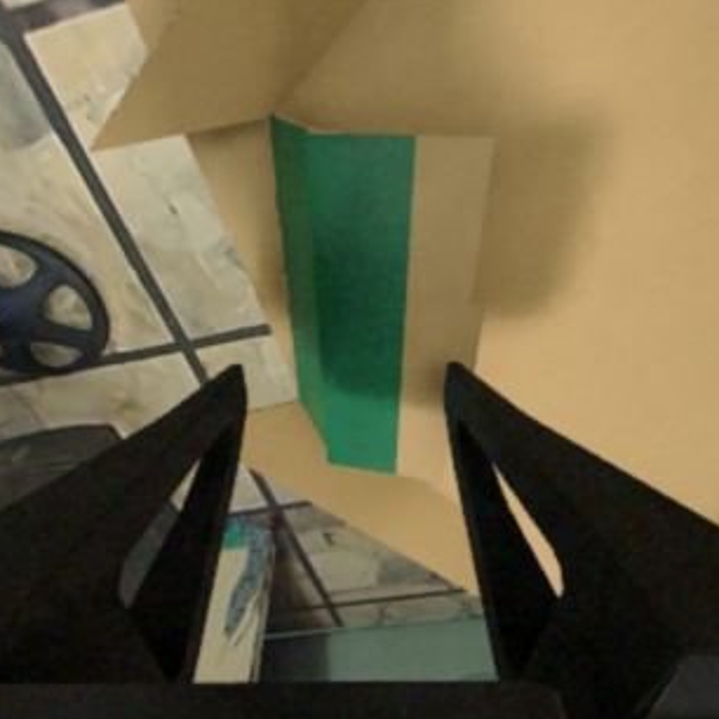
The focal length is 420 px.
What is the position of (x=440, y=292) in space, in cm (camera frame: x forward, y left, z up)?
(11.3, -2.2, 2.0)

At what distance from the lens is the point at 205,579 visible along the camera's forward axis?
97 mm

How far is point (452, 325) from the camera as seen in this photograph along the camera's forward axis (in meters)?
0.119

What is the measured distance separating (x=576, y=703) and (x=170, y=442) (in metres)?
0.069

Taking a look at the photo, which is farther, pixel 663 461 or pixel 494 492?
pixel 663 461

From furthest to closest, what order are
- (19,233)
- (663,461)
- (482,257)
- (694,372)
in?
1. (19,233)
2. (663,461)
3. (694,372)
4. (482,257)

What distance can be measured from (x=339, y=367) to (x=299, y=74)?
0.089 meters

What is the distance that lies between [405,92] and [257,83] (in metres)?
0.043

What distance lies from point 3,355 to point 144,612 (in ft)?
4.332

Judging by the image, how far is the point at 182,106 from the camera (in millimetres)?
102

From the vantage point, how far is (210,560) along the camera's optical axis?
99 mm

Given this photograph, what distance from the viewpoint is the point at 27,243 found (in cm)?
88.5

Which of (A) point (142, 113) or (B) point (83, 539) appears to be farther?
(A) point (142, 113)

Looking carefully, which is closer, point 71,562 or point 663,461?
point 71,562

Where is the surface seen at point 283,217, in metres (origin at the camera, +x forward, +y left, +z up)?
(0.134, 0.026, 0.050)

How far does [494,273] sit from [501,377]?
5.2 cm

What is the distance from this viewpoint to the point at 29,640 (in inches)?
1.86

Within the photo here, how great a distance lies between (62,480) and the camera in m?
0.065

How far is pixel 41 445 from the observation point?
1252 mm

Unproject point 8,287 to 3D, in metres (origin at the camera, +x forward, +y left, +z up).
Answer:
(0.930, 0.814, 0.181)

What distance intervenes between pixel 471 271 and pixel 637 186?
0.077 metres

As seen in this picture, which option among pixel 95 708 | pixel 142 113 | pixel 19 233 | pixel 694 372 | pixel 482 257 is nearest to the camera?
pixel 95 708

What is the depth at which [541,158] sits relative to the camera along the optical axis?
12.7 cm
